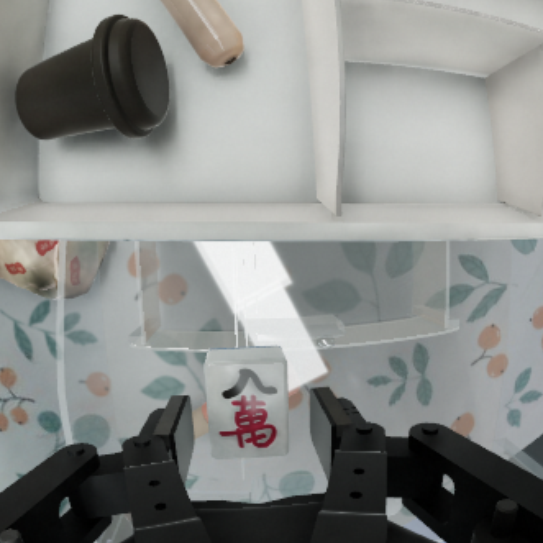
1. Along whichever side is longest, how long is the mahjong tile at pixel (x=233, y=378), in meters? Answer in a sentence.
In the real world, the longest dimension of the mahjong tile at pixel (x=233, y=378) is about 0.046m.
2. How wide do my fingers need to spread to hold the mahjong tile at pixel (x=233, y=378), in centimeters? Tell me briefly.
The mahjong tile at pixel (x=233, y=378) has a width of 3.2cm.
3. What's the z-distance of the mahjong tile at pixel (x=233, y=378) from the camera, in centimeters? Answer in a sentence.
The mahjong tile at pixel (x=233, y=378) has a depth from the camera of 15.7cm.
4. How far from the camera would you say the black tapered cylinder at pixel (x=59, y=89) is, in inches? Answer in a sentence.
The black tapered cylinder at pixel (x=59, y=89) appears at a camera distance of 3.1in.
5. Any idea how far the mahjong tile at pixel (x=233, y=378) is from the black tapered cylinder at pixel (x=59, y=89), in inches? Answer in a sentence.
distance from the mahjong tile at pixel (x=233, y=378) to the black tapered cylinder at pixel (x=59, y=89) is roughly 4.6in
